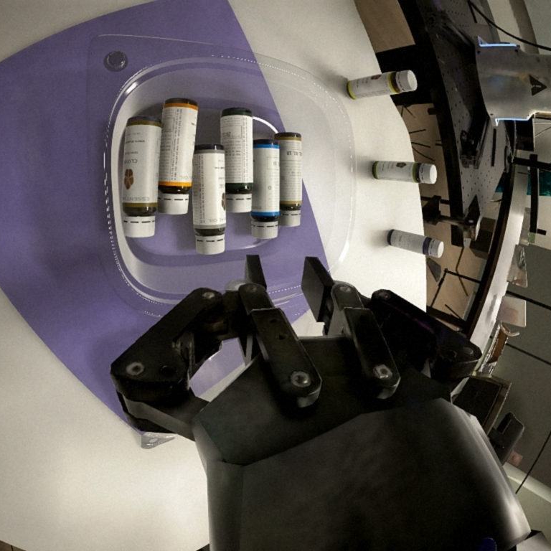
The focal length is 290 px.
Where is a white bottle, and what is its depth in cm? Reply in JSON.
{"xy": [209, 178], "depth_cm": 19.0}
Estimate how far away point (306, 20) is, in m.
0.212
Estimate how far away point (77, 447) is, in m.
0.221
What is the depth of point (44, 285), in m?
0.176
